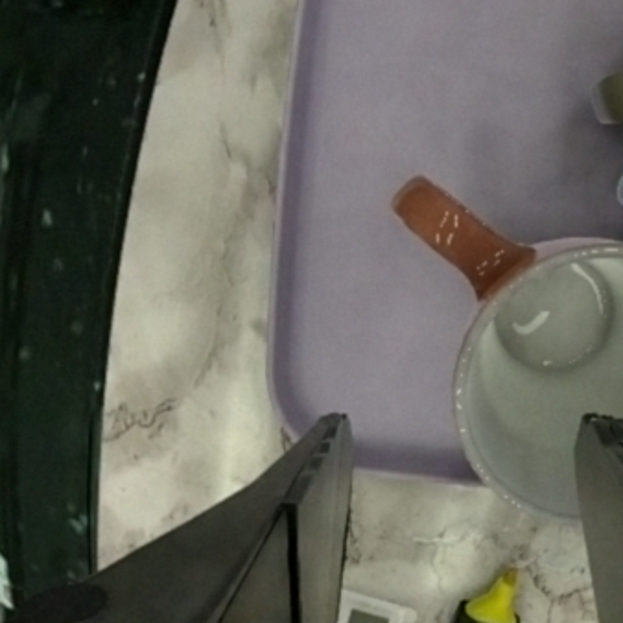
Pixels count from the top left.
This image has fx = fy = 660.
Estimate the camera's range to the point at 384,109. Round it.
22 cm

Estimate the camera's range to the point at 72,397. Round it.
27 cm

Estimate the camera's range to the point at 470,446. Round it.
14 cm

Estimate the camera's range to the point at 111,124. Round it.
24 cm

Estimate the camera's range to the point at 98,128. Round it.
24 cm

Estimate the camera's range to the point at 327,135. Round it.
22 cm

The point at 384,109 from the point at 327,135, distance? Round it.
2 cm

